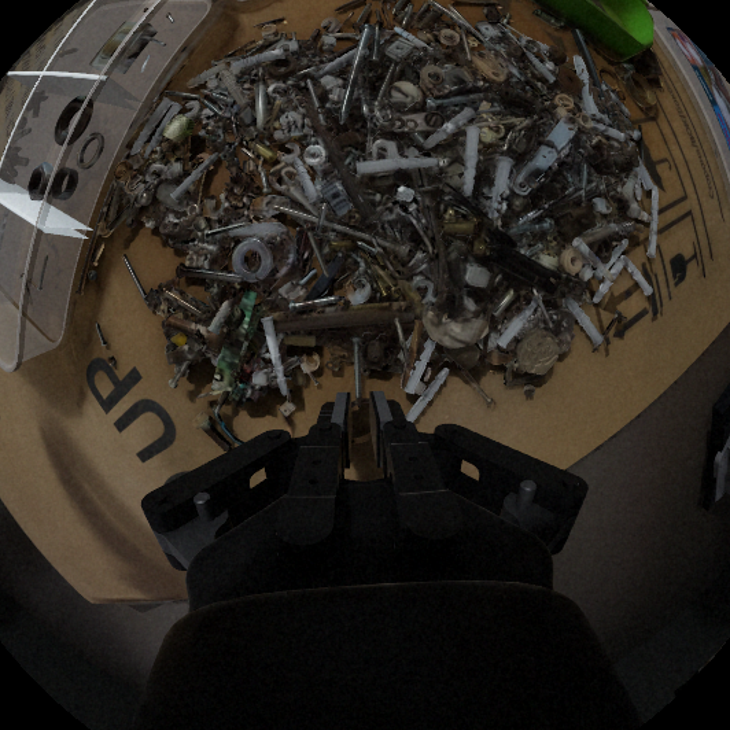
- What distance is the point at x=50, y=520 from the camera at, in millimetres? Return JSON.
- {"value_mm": 215}
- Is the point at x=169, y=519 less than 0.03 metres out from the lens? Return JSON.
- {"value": false}
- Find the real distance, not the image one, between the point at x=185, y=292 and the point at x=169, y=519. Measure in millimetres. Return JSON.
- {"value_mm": 131}
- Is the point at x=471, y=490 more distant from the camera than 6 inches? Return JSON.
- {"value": false}
